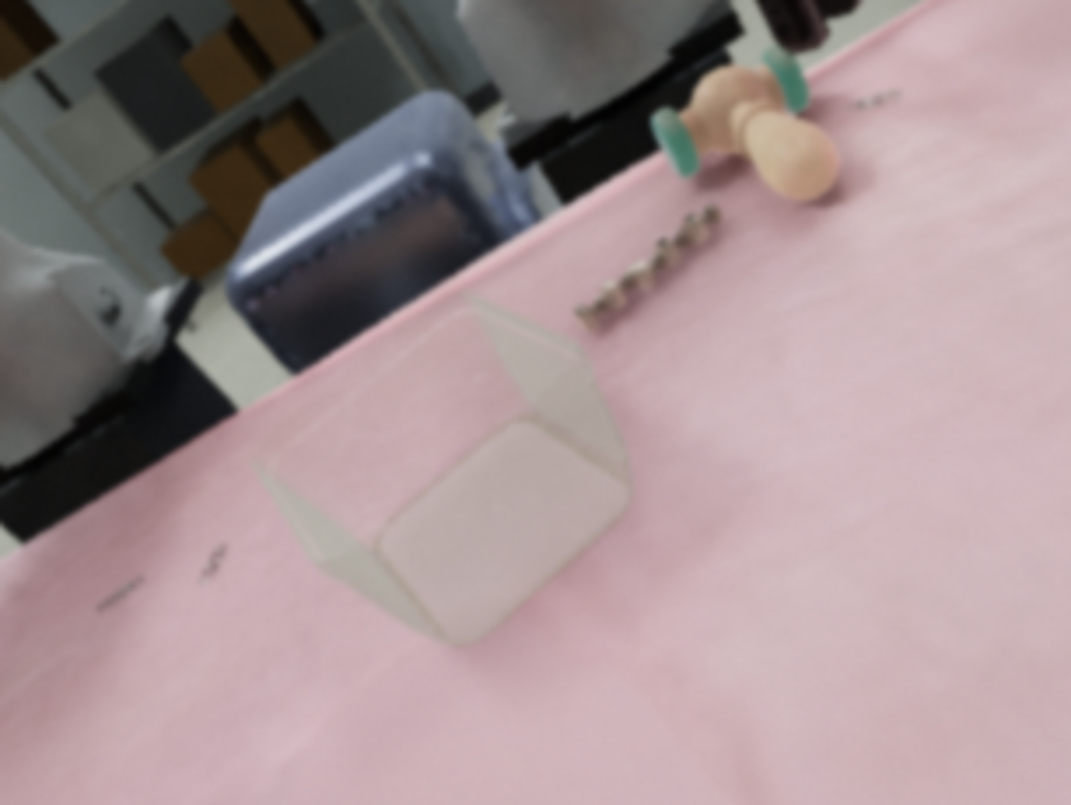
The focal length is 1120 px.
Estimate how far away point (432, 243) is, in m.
0.827
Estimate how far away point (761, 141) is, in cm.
48.3
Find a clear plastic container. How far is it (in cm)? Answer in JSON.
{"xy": [425, 439], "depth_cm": 46.8}
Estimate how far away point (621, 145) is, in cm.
73.0
